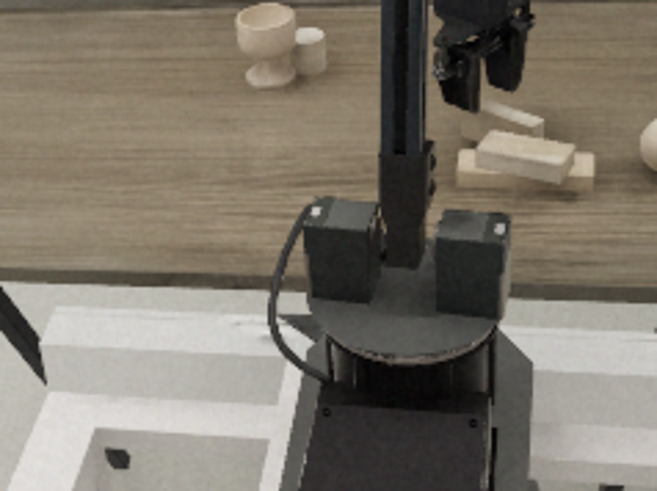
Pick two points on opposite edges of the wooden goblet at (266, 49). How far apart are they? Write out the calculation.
Real size ≈ 7.3 cm
Endpoints: (266, 3), (266, 91)
Apparent size = 91 - 3 = 88 px
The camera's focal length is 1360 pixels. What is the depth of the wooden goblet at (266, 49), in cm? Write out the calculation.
Depth = focal length · real size / apparent size = 1360 · 7.3 / 88 = 112.8 cm
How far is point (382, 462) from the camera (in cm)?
67.3
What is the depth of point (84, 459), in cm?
83.5
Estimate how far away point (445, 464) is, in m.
0.666
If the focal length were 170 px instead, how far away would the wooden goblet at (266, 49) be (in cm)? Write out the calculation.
Depth = focal length · real size / apparent size = 170 · 7.3 / 88 = 14.1 cm
